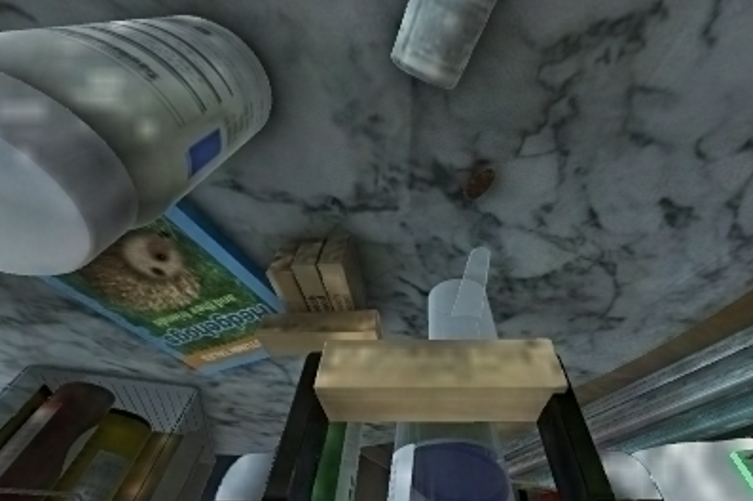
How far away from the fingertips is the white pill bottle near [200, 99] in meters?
About 0.113 metres.
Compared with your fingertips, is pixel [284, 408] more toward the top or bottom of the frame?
Bottom.
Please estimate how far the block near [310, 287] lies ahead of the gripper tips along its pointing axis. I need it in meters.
About 0.057 metres.
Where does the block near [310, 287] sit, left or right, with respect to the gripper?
Left.
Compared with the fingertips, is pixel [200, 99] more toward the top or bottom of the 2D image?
Top.
